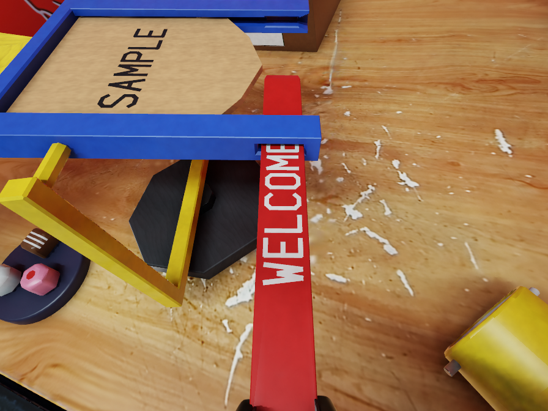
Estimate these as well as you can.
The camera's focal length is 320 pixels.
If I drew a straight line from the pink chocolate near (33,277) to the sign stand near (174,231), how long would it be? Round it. 4in
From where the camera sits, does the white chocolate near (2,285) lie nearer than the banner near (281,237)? No
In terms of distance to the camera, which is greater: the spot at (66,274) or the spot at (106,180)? The spot at (106,180)
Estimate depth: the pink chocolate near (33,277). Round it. 10in
